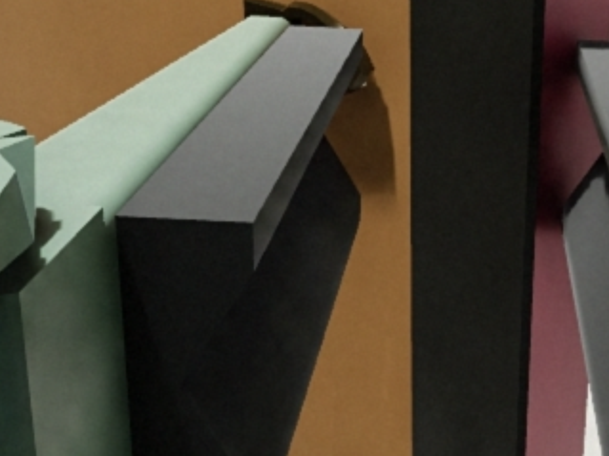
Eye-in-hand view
Query: In this picture, how far from the camera is the spot at <289, 96>? Give it in centimetres. No need to be exact.
Result: 8 cm
Query: In this picture, how far from the camera is the spot at <546, 222>? Give it in centimetres. No need to be exact.
Result: 10 cm
Query: In this picture, how far from the camera is the spot at <52, 77>? Give it in centimetres. No need to be exact.
Result: 18 cm
Query: In this picture, how far from the camera is the spot at <186, 224>? Give it in centimetres. No need to be exact.
Result: 6 cm
Query: In this picture, how far from the camera is the spot at <304, 315>? Give it in centimetres. No need to be exact.
Result: 8 cm
Query: In this picture, how far from the camera is the spot at <237, 115>? Give it in centimetres. No need to be exact.
Result: 7 cm
